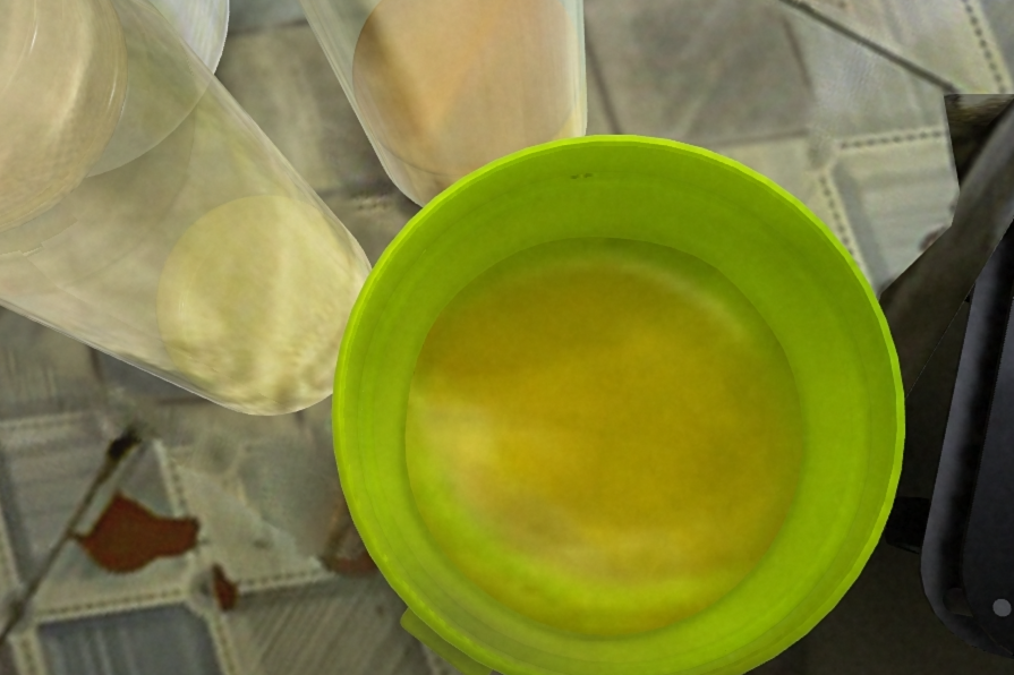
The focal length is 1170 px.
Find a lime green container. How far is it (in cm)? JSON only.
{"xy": [625, 350], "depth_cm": 31.8}
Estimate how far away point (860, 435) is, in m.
0.27
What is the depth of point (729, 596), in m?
0.30
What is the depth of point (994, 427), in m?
0.86
